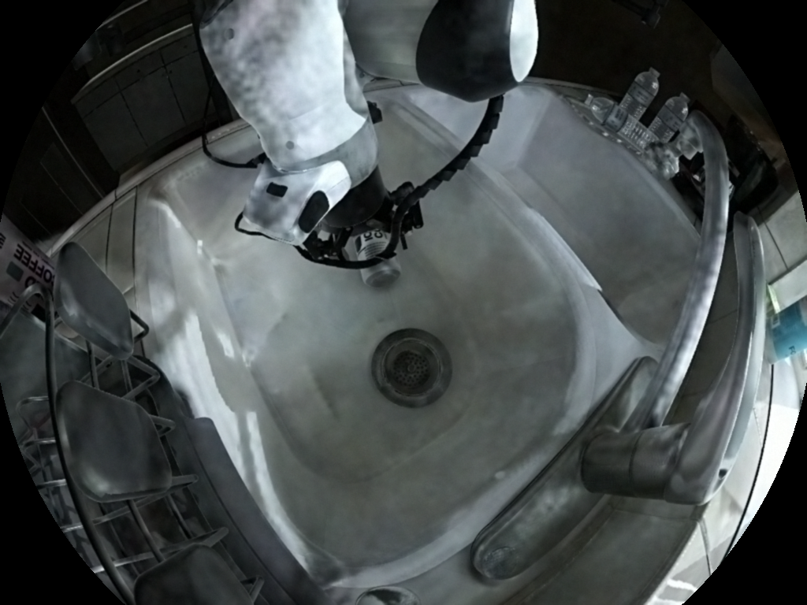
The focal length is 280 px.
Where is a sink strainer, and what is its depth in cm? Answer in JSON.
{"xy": [409, 373], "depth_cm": 40.6}
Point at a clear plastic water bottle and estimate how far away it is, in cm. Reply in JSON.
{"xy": [644, 135], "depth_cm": 38.8}
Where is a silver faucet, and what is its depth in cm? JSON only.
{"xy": [611, 468], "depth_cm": 12.3}
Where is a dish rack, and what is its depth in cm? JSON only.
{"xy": [120, 436], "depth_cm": 5.2}
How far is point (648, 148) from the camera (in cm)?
15.2
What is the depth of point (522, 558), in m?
0.123
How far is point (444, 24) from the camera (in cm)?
9.6
